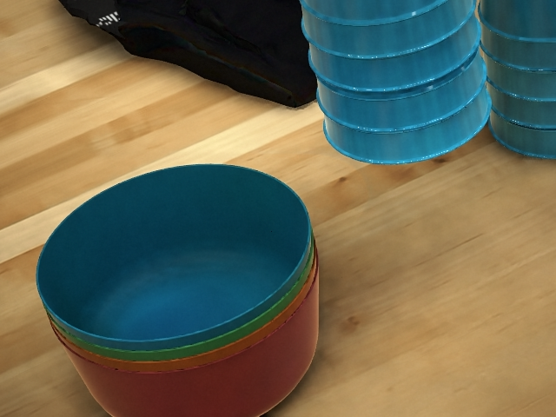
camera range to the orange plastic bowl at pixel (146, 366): 0.660 metres
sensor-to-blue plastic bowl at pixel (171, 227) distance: 0.756 metres
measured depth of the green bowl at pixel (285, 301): 0.668 metres
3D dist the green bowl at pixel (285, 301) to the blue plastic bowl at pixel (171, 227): 0.105 metres
